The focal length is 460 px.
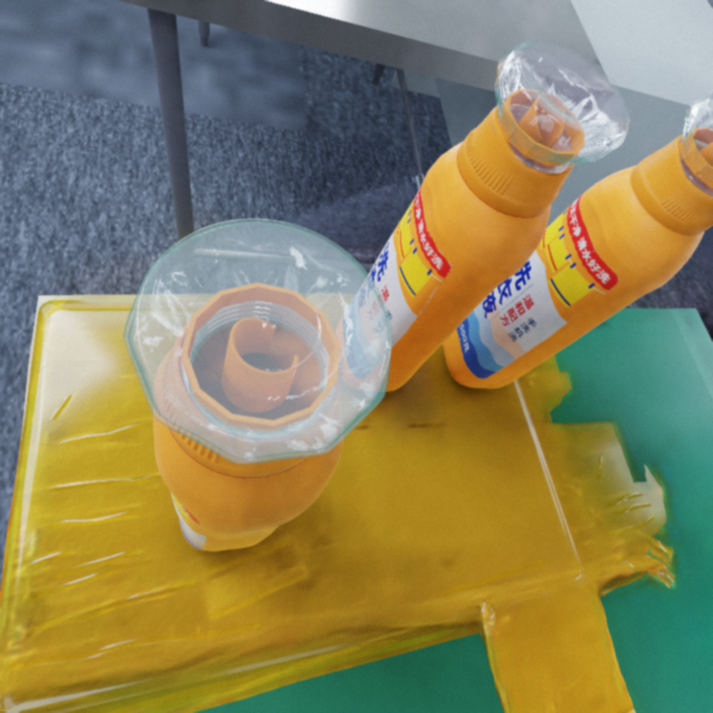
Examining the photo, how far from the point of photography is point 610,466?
0.49 metres

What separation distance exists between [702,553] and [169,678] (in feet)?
1.71

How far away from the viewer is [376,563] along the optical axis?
14.76 inches

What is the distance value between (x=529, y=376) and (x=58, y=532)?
0.46m

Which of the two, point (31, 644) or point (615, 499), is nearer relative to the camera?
point (31, 644)

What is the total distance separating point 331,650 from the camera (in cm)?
34.4

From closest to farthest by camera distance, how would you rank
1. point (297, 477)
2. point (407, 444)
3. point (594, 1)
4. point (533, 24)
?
point (297, 477), point (407, 444), point (533, 24), point (594, 1)

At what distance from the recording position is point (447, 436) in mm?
443

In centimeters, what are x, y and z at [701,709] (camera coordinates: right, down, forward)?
(31.0, 31.8, 41.0)

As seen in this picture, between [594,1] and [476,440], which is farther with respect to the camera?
[594,1]

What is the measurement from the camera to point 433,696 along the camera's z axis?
1.154 ft

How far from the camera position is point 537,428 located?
48.3 centimetres

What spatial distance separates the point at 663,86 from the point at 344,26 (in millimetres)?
722

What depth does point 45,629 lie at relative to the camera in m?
0.30

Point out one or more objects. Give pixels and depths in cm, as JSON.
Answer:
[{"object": "orange bottle", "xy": [424, 276], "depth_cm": 27.4}]

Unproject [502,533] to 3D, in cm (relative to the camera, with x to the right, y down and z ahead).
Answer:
(13.4, 16.2, 41.8)

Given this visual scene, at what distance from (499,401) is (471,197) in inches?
11.56

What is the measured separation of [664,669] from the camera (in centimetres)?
41.5
